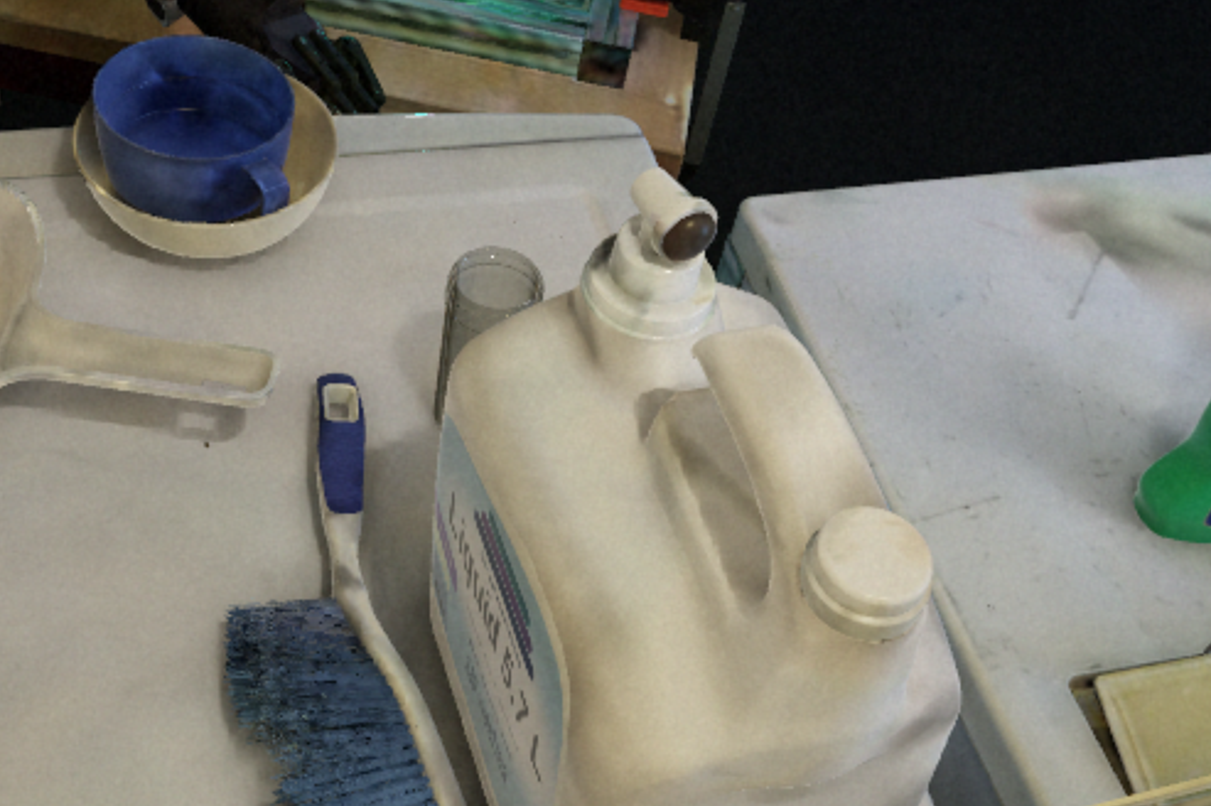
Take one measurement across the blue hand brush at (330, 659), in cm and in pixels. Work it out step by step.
Real size: about 7.3 cm
Endpoints: (228, 687), (391, 643)
Size in pixels = sqrt((391 - 228)^2 + (687 - 643)^2) = 169 px
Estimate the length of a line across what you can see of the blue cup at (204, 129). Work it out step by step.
Real size: about 10.2 cm
Endpoints: (96, 129), (292, 129)
Size in pixels = 292 - 96 = 196 px
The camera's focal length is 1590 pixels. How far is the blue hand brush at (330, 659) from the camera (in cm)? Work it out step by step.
Distance from the camera = focal length * real size / size in pixels = 1590 * 7.3 / 169 = 68.7 cm
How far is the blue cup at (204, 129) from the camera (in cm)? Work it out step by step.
Distance from the camera = focal length * real size / size in pixels = 1590 * 10.2 / 196 = 82.7 cm
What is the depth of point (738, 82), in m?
2.735
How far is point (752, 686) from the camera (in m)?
0.514
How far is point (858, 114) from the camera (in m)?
2.721
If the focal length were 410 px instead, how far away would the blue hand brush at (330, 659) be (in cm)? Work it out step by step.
Distance from the camera = focal length * real size / size in pixels = 410 * 7.3 / 169 = 17.7 cm
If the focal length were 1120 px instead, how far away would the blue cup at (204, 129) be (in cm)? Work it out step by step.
Distance from the camera = focal length * real size / size in pixels = 1120 * 10.2 / 196 = 58.3 cm
